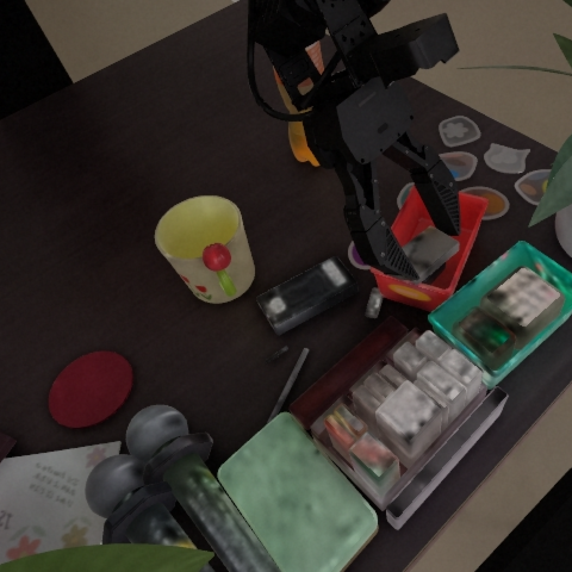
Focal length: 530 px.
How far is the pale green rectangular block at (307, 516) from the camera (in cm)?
45.7
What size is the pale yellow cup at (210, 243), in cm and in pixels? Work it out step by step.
True span ≈ 12.3 cm
Endpoints: (178, 203), (246, 289)
Span in pixels = √((246 − 178)² + (289 − 203)²) = 110 px
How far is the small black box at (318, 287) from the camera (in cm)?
60.9
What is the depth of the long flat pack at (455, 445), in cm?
46.4
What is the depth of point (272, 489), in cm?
46.1
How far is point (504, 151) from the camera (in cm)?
74.0
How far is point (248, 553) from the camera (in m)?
0.435
